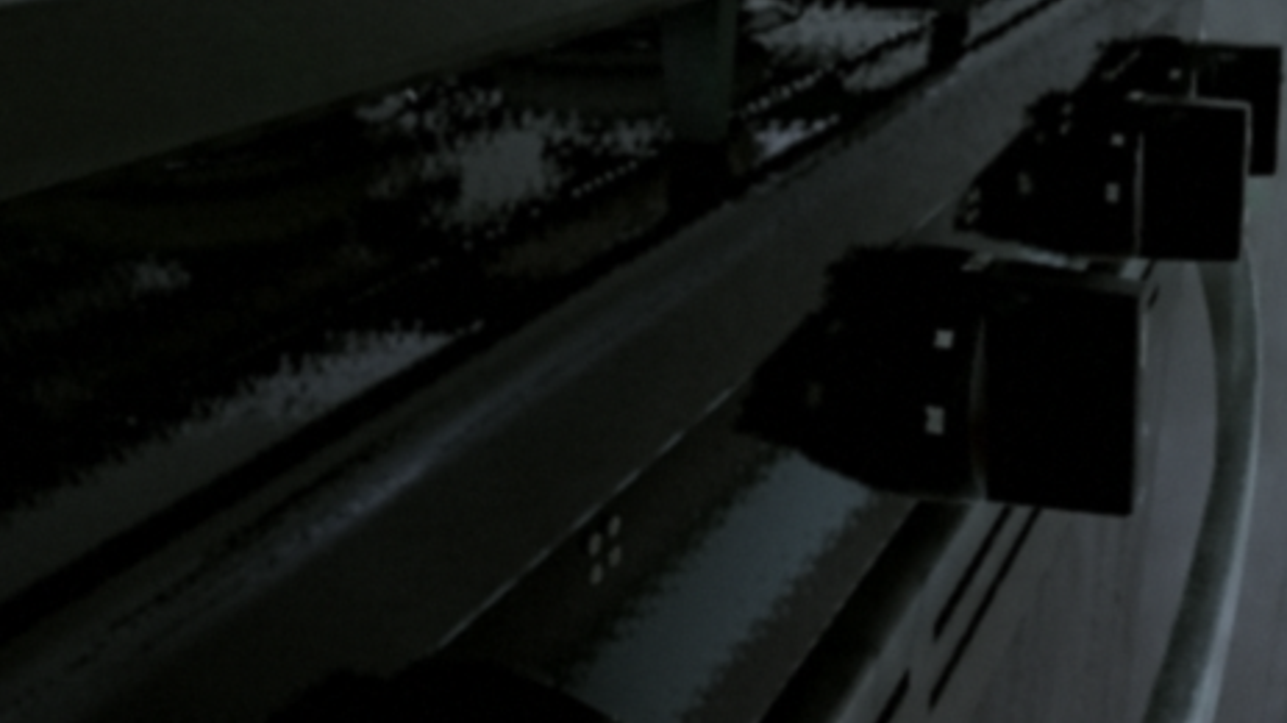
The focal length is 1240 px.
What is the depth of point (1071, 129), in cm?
35.6
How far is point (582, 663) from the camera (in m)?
0.16
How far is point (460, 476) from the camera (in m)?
0.11
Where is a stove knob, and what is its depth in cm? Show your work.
Location: (968, 376)
Edge pixels: (875, 368), (1144, 391)
Apparent size = √((1144 − 875)² + (391 − 368)²) = 270 px
Physical size ≈ 5.0 cm
Distance = focal length × physical size ÷ apparent size = 1240 × 5.0 ÷ 270 = 23.0 cm
